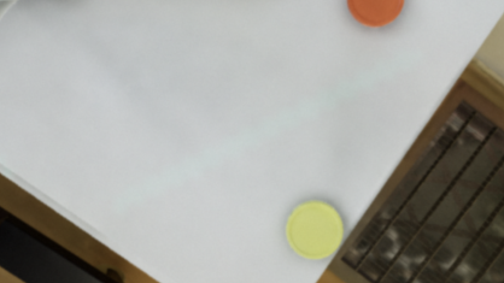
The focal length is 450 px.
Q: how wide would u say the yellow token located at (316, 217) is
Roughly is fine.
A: ~3 cm
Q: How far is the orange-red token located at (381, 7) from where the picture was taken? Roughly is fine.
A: ~26 cm
